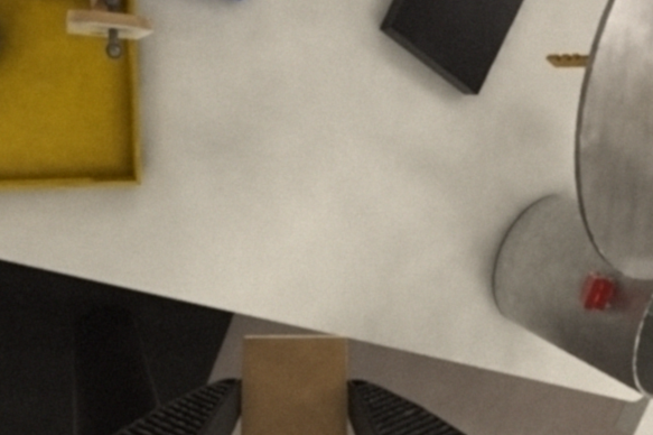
1. Relative to the TCP, is the yellow tray at (x=11, y=112) off to the right? True or false?
false
2. How far is the yellow tray at (x=11, y=112) beyond where the jaws currently end, along the gripper axis?
Still 13.5 cm.
